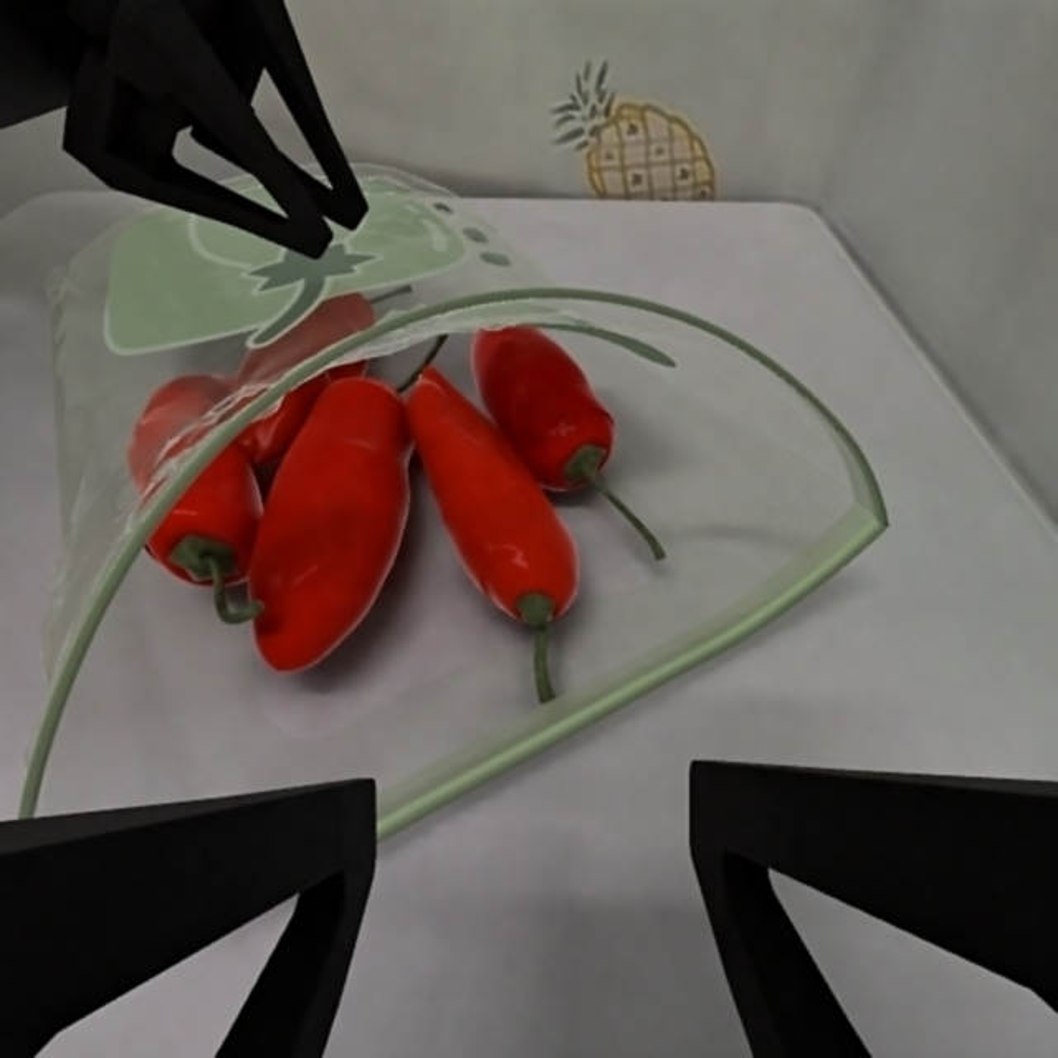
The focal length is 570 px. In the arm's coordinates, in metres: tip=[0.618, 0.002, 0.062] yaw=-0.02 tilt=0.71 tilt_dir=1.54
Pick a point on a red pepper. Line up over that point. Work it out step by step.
Red pepper: pixel (305, 592)
Spot straight below the gripper: (527, 892)
Gap right in the image ≈ -0.062 m
Gap up in the image ≈ 0.067 m
Image right, in the arm's axes = (cos(yaw), sin(yaw)) = (cos(-0.02), sin(-0.02)) = (1.000, -0.020)
Image up, in the arm's axes = (-sin(yaw), cos(yaw)) = (0.020, 1.000)
Move = gap right · image right + gap up · image up = -0.062 · (1.000, -0.020) + 0.067 · (0.020, 1.000) = (-0.061, 0.068) m
Target = tip + move = (0.618, 0.002) + (-0.061, 0.068) = (0.557, 0.070) m
Distance to move = √((-0.061)² + 0.068²) = 0.091 m
Lined up already (within 0.02 m)? 0.091 ≥ 0.02, so no
